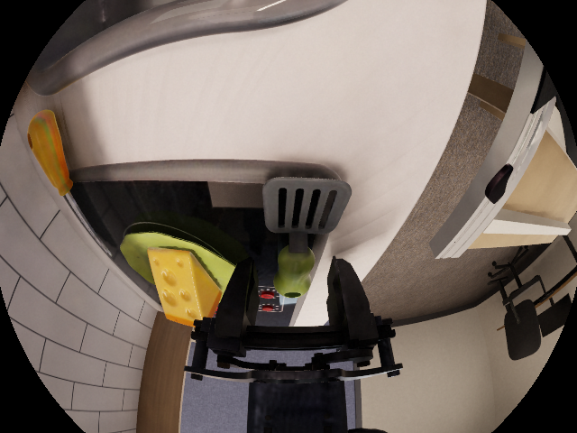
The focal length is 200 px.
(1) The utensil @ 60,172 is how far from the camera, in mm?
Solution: around 61mm
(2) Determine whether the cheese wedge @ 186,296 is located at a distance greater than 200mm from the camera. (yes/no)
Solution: no
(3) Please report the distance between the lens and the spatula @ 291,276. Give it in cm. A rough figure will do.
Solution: around 10cm
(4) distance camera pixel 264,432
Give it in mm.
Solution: around 32mm
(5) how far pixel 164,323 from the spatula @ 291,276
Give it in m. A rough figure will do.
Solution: around 0.30m
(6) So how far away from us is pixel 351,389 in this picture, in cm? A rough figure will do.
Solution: around 59cm
